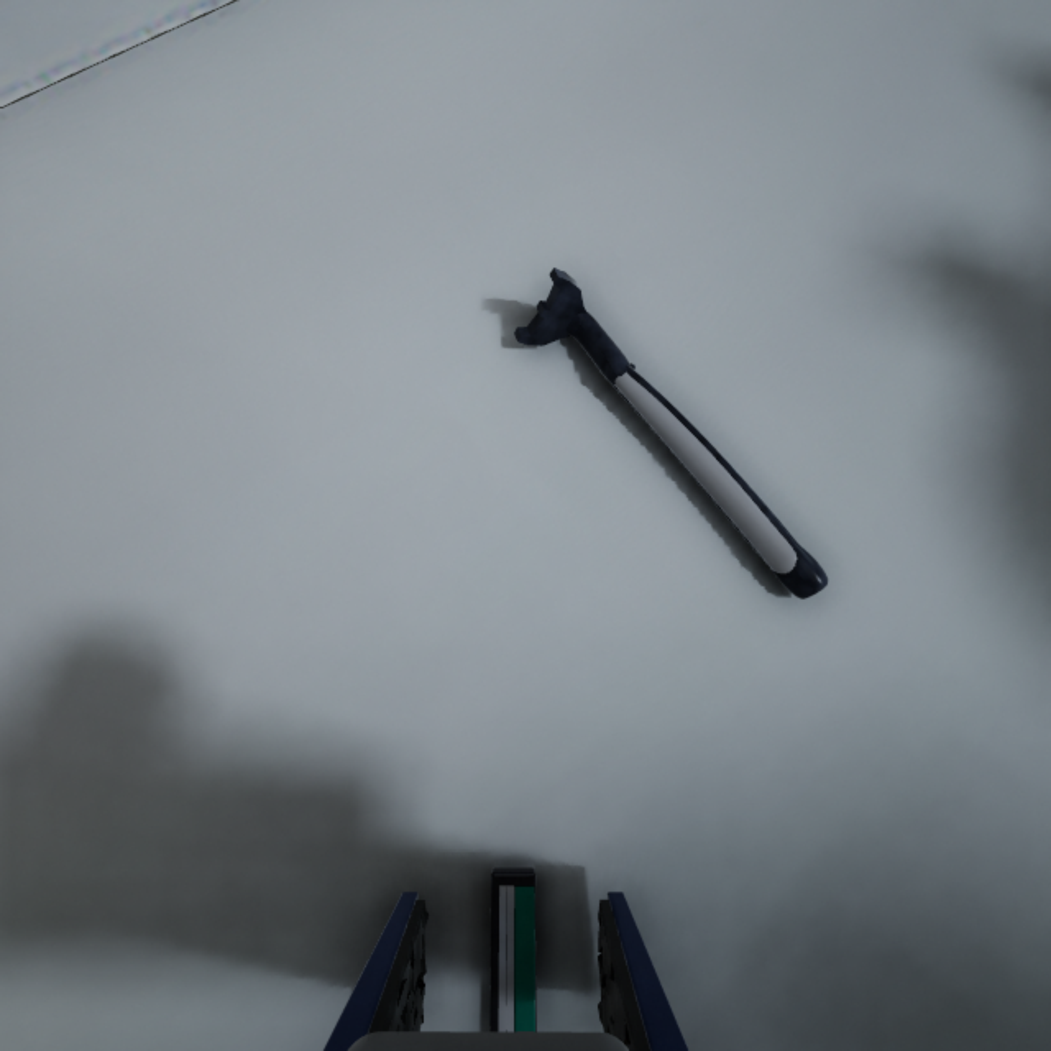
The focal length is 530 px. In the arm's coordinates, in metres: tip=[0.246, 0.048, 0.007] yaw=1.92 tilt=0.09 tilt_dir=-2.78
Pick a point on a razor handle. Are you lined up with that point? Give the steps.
Razor handle: at (739, 501)
Going straight down, the gripper lands at: (513, 945)
Error right in the picture ≈ 0.062 m
Error up in the picture ≈ 0.108 m
Picture right, in the arm's axes = (cos(yaw), sin(yaw)) = (cos(1.92), sin(1.92)) = (-0.342, 0.940)
Picture up, in the arm's axes = (-sin(yaw), cos(yaw)) = (-0.940, -0.342)
Move = error right × picture right + error up × picture up = 0.062 × (-0.342, 0.940) + 0.108 × (-0.940, -0.342) = (-0.123, 0.021) m
Target = tip + move = (0.246, 0.048) + (-0.123, 0.021) = (0.123, 0.069) m
Length of the move = √((-0.123)² + 0.021²) = 0.125 m
Lined up (within 0.02 m)? 0.125 ≥ 0.02, so no
